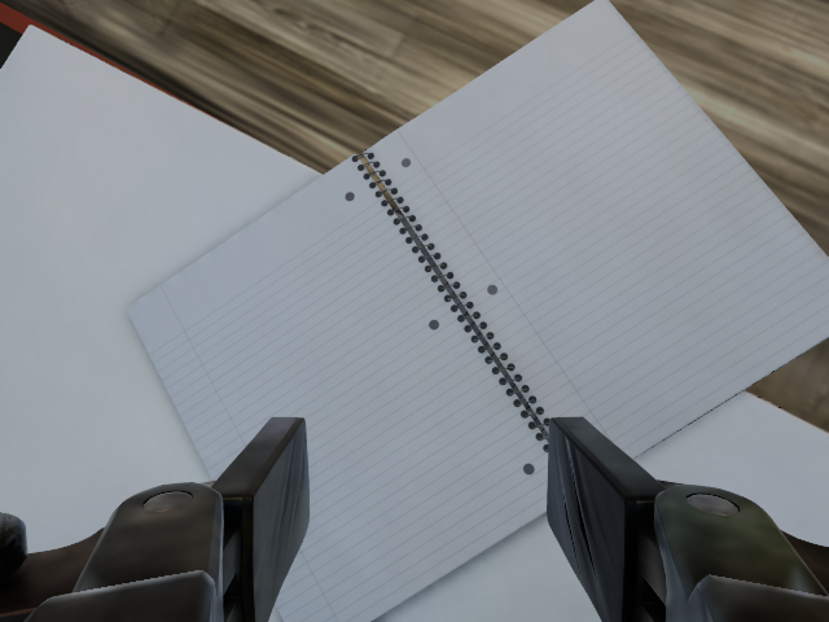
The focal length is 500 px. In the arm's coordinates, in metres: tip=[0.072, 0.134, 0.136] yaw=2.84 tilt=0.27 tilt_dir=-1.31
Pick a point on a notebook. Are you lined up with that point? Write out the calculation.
Notebook: pixel (597, 230)
Going straight down, the gripper lands at: (468, 410)
Offset right in the picture: about 0.086 m
Offset up in the picture: about 0.117 m
Picture right, in the arm's axes = (cos(yaw), sin(yaw)) = (cos(2.84), sin(2.84)) = (-0.955, 0.297)
Picture up, in the arm's axes = (-sin(yaw), cos(yaw)) = (-0.297, -0.955)
Move = offset right * picture right + offset up * picture up = 0.086 * (-0.955, 0.297) + 0.117 * (-0.297, -0.955) = (-0.117, -0.086) m
Target = tip + move = (0.072, 0.134) + (-0.117, -0.086) = (-0.045, 0.048) m
Distance to move = sqrt((-0.117)^2 + (-0.086)^2) = 0.145 m
Lined up (within 0.02 m)? 0.145 >= 0.02, so no
